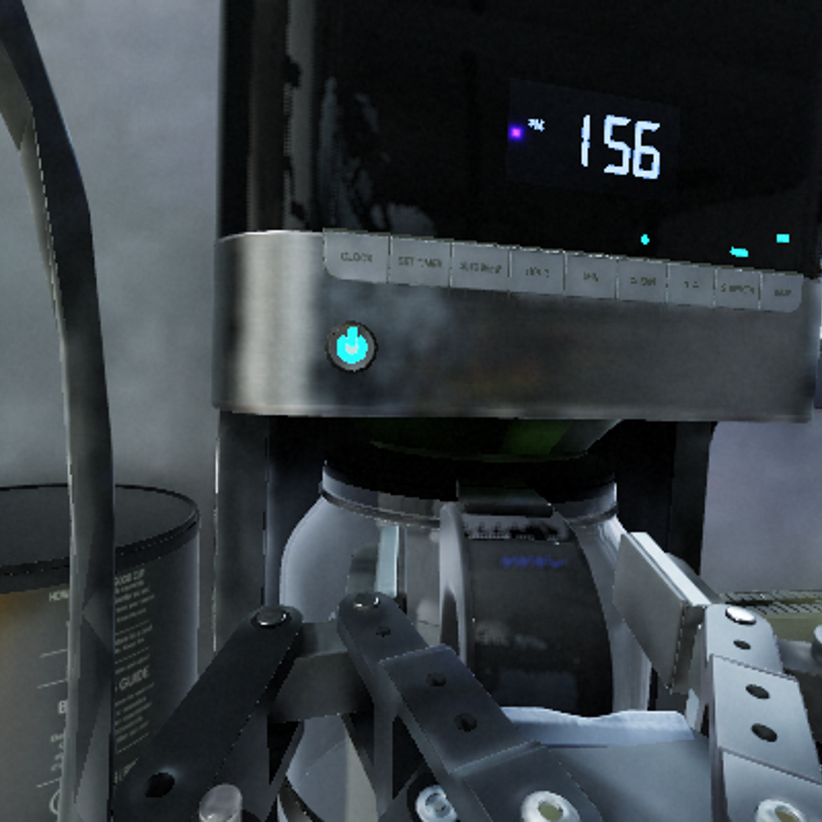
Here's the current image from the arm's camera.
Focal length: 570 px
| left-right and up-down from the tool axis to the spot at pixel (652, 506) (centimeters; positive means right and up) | 7.9, -2.2 |
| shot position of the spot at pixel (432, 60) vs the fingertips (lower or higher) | higher |
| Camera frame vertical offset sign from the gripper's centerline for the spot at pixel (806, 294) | up |
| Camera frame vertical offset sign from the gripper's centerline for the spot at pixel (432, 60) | up |
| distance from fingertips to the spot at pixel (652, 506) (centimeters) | 12.1 |
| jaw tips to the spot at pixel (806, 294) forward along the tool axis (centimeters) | 3.3 |
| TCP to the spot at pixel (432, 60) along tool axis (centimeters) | 0.8 |
